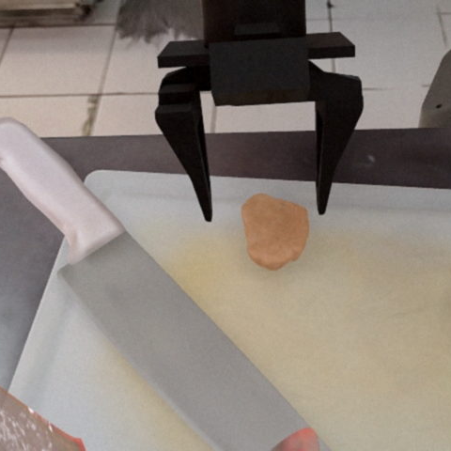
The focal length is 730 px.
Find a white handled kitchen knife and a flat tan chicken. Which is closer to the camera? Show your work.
White handled kitchen knife: pixel (234, 385), depth ≈ 38.0 cm
Flat tan chicken: pixel (279, 233), depth ≈ 43.2 cm
Comparison: 38.0 < 43.2
Closer to the camera: white handled kitchen knife
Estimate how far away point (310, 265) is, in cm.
43.2
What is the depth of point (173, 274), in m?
0.432
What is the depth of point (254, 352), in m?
0.397
